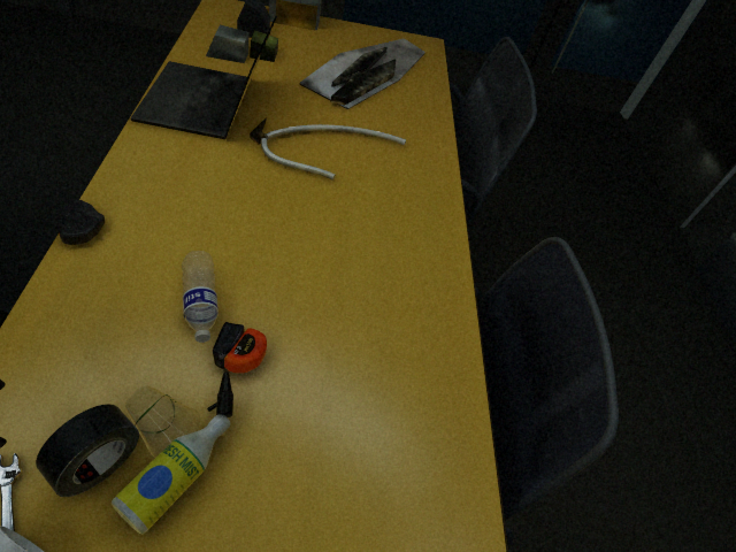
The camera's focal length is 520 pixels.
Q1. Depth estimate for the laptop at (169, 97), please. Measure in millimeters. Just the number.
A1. 1382

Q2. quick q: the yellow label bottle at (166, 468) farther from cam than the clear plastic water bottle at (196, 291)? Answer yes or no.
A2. No.

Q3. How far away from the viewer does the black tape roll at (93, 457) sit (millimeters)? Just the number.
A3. 753

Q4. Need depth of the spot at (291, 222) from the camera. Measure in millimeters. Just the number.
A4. 1180

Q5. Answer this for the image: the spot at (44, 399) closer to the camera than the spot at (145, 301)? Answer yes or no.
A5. Yes.

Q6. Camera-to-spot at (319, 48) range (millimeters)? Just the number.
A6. 1726

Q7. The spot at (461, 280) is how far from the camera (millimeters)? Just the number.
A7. 1163

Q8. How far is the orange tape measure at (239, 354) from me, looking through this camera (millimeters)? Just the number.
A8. 891

